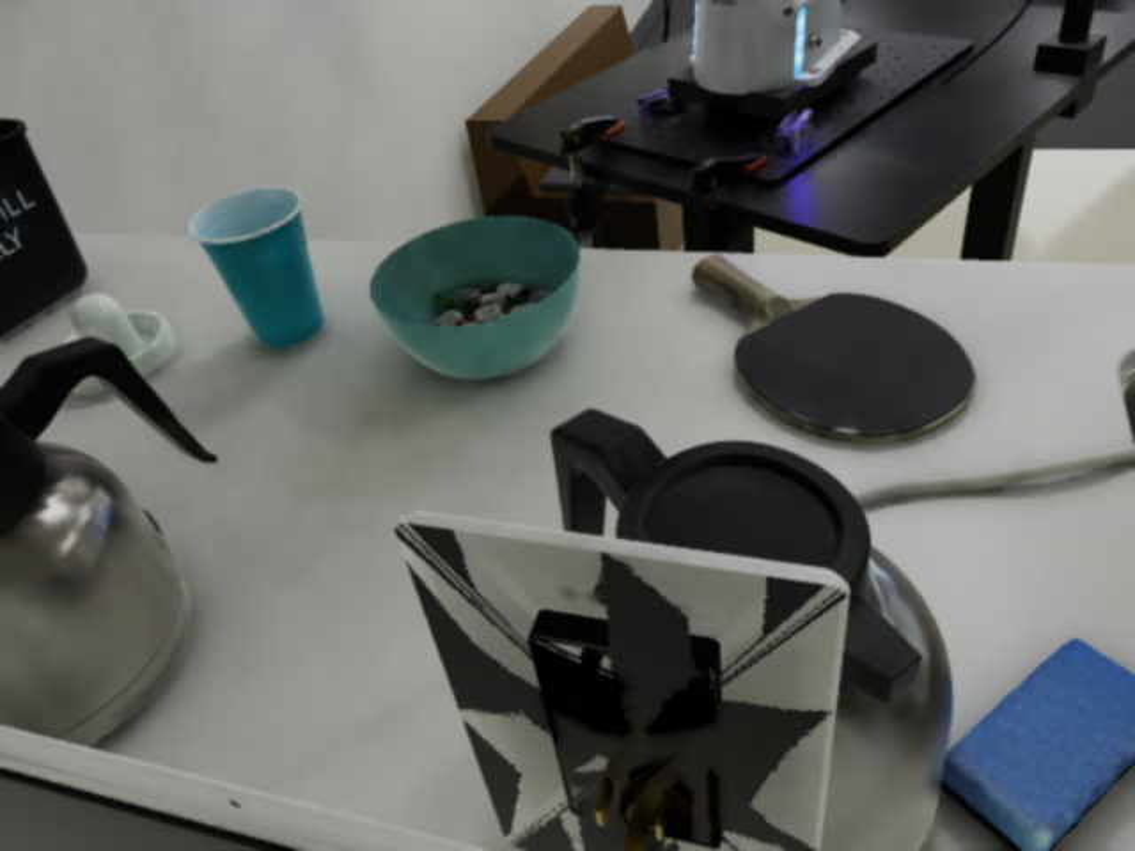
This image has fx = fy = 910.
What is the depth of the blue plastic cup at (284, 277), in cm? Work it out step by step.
Physical size ~ 13.7 cm
Edge pixels: (231, 193), (318, 331)
Apparent size = sqrt((318 - 231)**2 + (331 - 193)**2) = 163 px
Distance from the camera = focal length * physical size / apparent size = 910 * 13.7 / 163 = 76.5 cm
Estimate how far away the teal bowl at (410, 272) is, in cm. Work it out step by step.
Physical size ~ 16.6 cm
Edge pixels: (371, 297), (576, 297)
Apparent size = 576 - 371 = 205 px
Distance from the camera = focal length * physical size / apparent size = 910 * 16.6 / 205 = 73.7 cm
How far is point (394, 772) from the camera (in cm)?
46.5
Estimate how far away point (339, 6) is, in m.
1.749
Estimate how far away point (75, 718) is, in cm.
47.8
